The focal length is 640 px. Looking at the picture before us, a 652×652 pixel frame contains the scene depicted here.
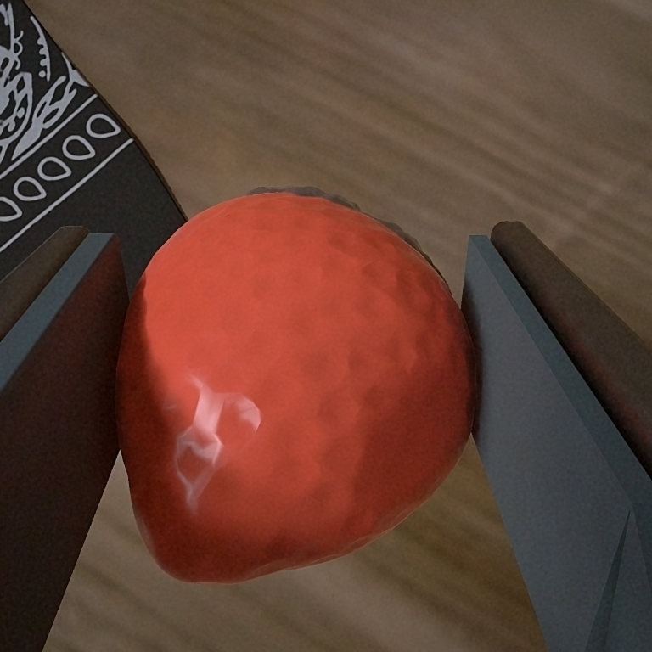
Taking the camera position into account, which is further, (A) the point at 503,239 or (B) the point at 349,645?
(B) the point at 349,645

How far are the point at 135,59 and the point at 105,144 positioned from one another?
2.8cm

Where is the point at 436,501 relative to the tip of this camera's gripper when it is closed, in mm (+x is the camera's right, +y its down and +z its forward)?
(33, 47, 87)

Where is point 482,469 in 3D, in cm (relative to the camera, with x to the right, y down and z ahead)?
(4.0, 3.7, 16.4)

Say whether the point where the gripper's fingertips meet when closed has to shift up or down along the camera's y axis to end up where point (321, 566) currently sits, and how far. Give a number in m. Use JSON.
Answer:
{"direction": "down", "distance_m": 0.066}

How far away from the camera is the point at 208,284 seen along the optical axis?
0.198 ft

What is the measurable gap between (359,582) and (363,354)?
12.7cm

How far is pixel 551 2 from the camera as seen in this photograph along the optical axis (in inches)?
6.75

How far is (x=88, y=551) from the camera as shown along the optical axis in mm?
180

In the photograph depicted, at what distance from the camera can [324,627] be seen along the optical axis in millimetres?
167

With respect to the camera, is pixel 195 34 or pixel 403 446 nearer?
pixel 403 446

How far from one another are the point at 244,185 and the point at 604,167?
97 mm

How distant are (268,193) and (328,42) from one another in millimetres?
128

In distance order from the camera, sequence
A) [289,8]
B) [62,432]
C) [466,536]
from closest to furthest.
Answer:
[62,432]
[466,536]
[289,8]

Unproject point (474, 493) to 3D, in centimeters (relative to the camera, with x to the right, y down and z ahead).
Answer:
(3.8, 4.3, 16.4)

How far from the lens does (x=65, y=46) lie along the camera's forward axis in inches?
7.67

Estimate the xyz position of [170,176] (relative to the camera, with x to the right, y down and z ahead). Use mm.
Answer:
(-45, -44, 185)

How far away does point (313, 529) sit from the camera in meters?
0.06

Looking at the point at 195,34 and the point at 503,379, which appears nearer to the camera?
the point at 503,379

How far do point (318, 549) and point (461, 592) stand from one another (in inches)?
4.64

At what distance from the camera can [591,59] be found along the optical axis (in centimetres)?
16.9

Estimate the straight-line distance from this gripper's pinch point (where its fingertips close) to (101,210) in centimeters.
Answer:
12.8

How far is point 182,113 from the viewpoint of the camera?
187 mm

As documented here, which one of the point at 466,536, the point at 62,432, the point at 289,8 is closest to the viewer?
the point at 62,432

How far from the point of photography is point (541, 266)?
6.2cm

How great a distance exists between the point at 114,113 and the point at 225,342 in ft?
0.52

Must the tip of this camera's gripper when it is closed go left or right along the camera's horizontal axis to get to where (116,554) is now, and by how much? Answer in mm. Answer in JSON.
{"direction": "left", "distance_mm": 55}
